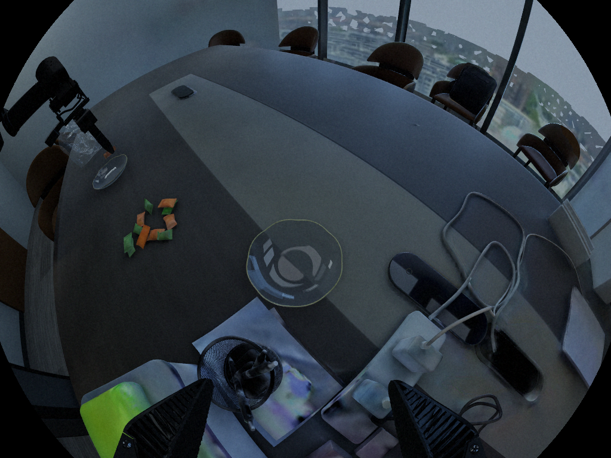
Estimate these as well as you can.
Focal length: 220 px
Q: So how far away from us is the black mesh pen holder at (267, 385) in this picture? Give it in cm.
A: 21.7 cm
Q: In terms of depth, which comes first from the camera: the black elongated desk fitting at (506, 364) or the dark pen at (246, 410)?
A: the dark pen
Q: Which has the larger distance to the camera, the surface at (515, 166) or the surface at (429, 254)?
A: the surface at (515, 166)
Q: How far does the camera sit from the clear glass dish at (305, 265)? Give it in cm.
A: 37.0 cm
